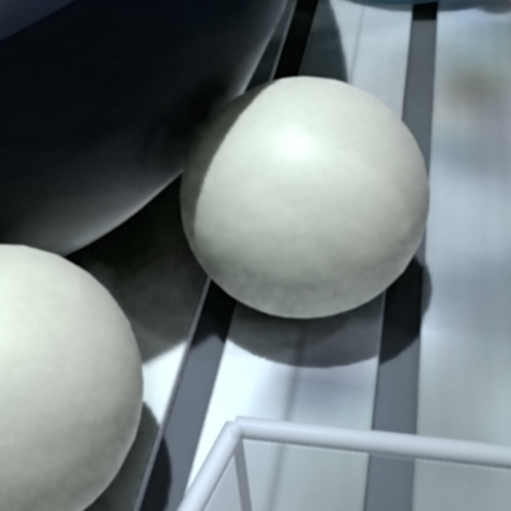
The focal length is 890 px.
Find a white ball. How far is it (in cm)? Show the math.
Pixel: (342, 179)
Opposite edges: (179, 197), (429, 197)
Size in the image = 429 - 179 = 250 px
True size ≈ 5.5 cm
Distance from the camera = focal length · true size / size in the image = 890 · 5.5 / 250 = 19.6 cm
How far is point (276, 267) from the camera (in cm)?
18.7
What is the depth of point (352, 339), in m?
0.211
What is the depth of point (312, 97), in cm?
19.2
